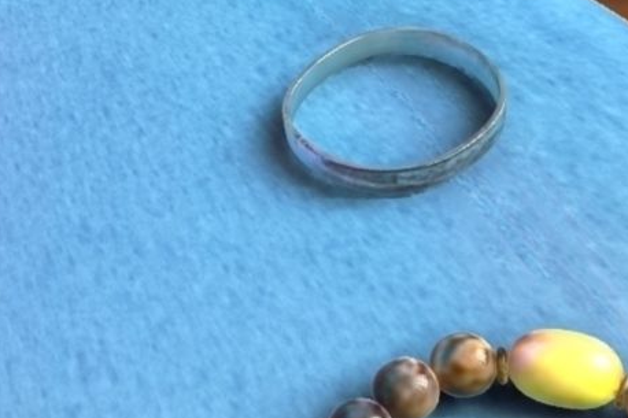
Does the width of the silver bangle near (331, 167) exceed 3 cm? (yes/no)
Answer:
Yes
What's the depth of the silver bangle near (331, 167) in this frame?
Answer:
About 19.0 cm.
